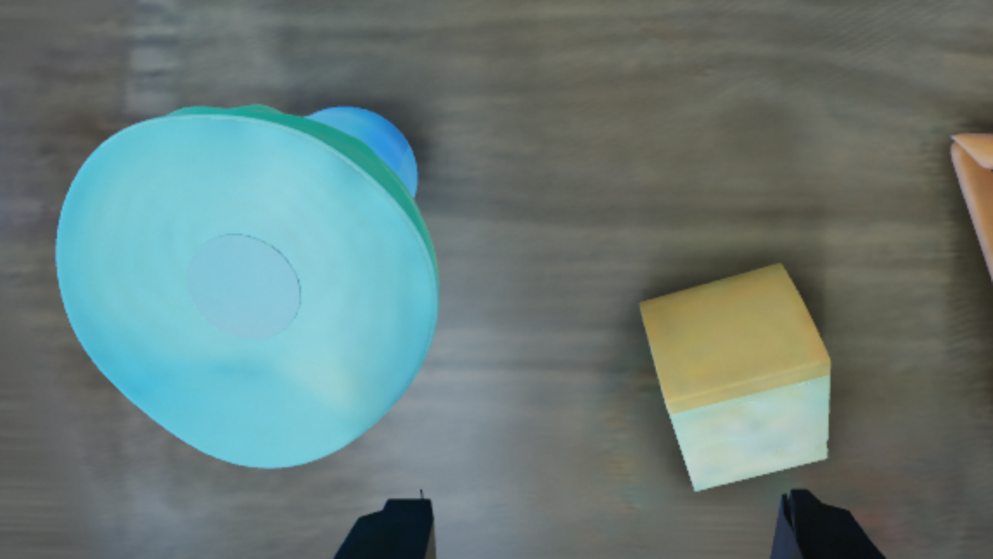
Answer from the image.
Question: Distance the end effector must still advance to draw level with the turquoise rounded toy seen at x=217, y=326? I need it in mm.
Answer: 8 mm or so.

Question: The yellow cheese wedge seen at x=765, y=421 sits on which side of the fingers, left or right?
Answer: The yellow cheese wedge seen at x=765, y=421? right.

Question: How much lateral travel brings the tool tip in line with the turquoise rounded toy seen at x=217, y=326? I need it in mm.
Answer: I'd say 62 mm to the left.

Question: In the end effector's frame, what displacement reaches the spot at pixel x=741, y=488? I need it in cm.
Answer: In the end effector's own frame, reaching the spot at pixel x=741, y=488 takes a move of 4.3 cm to the right, 4.8 cm down and 8.4 cm forward.

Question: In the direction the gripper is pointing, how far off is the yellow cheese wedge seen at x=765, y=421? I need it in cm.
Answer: Close to 6.2 cm.

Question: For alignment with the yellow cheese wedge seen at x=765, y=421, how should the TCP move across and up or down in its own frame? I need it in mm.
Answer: The alignment correction needed for the yellow cheese wedge seen at x=765, y=421 in the tool frame is 42 mm to the right and 13 mm down.

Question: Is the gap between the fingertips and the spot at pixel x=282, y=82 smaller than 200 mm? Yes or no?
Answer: Yes

